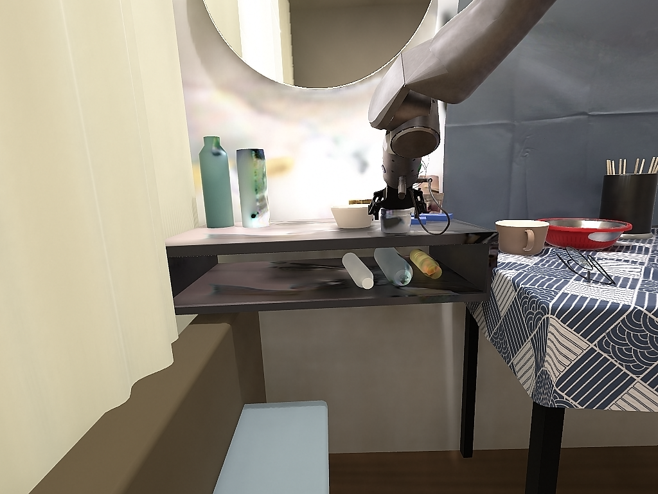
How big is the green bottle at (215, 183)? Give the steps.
Physical size ~ 22.9 cm
Opposite edges: (211, 136), (220, 227)
Size in the image = sqrt((220 - 211)**2 + (227 - 136)**2) = 91 px
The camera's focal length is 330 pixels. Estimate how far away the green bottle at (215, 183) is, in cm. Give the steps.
Depth = focal length * physical size / size in the image = 330 * 22.9 / 91 = 83.0 cm
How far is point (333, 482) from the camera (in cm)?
103.2
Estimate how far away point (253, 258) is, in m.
1.01
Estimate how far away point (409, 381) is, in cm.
108.3
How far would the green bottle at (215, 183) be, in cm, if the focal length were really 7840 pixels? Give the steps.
Depth = focal length * physical size / size in the image = 7840 * 22.9 / 91 = 1972.9 cm
